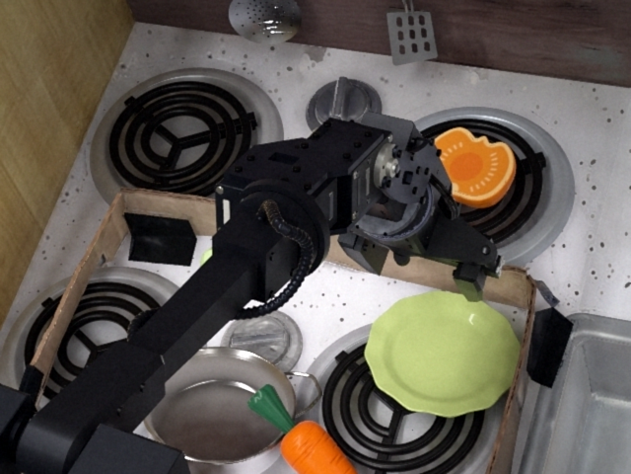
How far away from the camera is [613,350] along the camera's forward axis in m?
0.977

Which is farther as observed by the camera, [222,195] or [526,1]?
[526,1]

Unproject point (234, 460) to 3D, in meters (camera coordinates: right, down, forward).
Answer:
(-0.048, 0.131, 0.918)

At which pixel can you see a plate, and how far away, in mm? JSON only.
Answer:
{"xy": [446, 343], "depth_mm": 968}

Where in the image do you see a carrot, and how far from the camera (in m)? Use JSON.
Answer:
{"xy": [311, 451], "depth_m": 0.917}

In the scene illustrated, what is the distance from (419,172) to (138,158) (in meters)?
0.346

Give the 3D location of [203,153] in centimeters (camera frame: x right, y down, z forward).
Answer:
(-7.7, -5.7, 108.3)

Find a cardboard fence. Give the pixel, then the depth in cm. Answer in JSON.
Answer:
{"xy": [44, 352], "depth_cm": 99.7}

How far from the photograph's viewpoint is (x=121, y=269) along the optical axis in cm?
105.4

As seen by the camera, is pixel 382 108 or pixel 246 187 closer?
pixel 246 187

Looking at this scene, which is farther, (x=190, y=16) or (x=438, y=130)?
(x=190, y=16)

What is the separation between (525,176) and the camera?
1.028 m

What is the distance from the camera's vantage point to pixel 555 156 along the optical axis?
104.2cm

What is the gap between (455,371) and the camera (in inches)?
37.53

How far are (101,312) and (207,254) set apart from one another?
8.2cm

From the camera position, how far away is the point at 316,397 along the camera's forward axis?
3.161 ft

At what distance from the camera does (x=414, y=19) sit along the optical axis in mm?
1054

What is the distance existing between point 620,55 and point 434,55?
0.125 m

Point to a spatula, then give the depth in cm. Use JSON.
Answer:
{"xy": [413, 56], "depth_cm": 107.7}

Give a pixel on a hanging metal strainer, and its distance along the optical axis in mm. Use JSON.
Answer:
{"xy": [244, 18], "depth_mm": 1098}

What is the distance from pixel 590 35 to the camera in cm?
103.7

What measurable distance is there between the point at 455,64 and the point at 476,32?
44 millimetres
